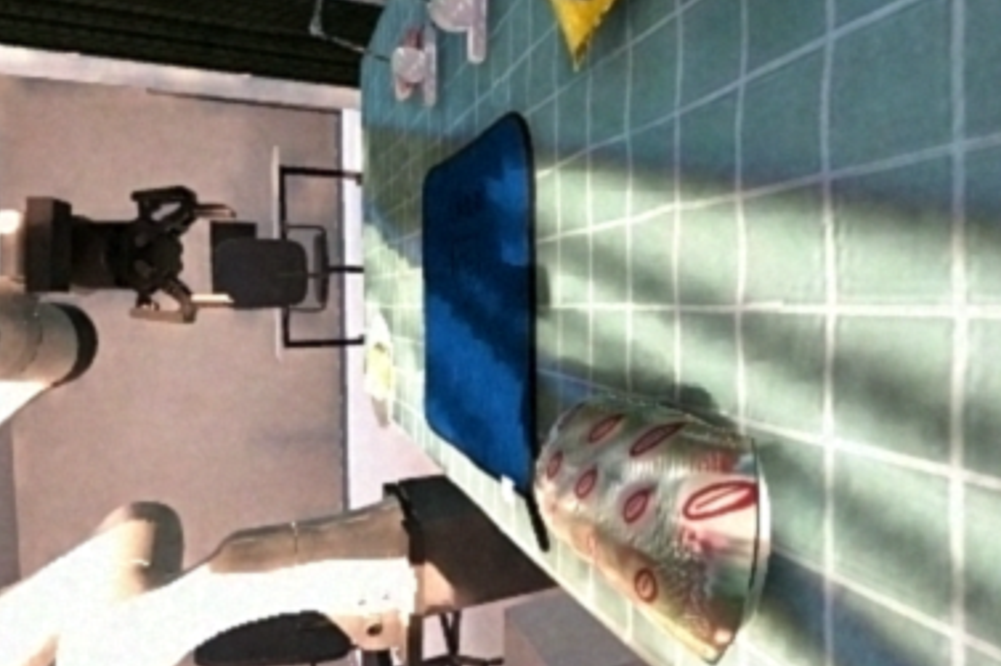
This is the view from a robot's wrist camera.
Prompt: Set the gripper width for the silver packet @ x=606, y=505: how wide is it? I need it in centimeters.
Response: Around 12.8 cm, I'd say.

Prompt: Give the depth of the blue towel relative to the camera. I need it in centimeters.
Response: The blue towel sits about 50.1 cm away.

